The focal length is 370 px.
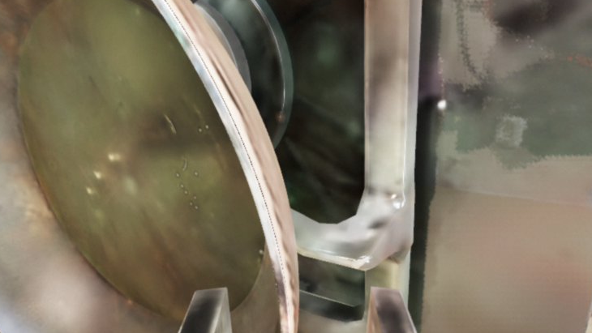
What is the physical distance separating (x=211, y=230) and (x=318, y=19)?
0.306 feet

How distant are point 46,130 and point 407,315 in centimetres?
17.1

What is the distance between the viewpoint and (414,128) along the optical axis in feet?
0.42

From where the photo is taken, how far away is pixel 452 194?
0.485 feet

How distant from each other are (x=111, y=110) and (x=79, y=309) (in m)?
0.11

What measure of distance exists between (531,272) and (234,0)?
164mm

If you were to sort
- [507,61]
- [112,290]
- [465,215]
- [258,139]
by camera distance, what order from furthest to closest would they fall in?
1. [112,290]
2. [465,215]
3. [507,61]
4. [258,139]

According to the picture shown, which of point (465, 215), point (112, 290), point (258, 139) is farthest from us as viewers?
point (112, 290)

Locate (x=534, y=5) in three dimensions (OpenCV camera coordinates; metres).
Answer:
(0.075, -0.051, 0.115)

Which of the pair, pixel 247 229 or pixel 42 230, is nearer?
pixel 247 229

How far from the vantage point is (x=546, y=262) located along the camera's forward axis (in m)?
0.14

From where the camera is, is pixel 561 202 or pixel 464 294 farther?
pixel 464 294

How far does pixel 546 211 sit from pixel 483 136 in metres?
0.04

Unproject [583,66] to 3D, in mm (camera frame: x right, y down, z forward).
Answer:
(89, -31, 114)

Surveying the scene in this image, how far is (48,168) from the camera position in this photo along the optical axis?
17.9 cm

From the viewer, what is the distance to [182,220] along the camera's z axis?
142 millimetres

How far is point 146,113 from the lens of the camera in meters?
0.13

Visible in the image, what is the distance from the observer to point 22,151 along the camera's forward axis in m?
0.18

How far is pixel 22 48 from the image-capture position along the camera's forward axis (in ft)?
0.51

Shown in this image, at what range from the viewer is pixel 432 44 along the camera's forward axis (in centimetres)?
13.3

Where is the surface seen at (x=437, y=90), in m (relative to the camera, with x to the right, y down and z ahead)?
(0.053, -0.028, 0.137)

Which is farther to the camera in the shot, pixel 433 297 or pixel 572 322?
pixel 433 297
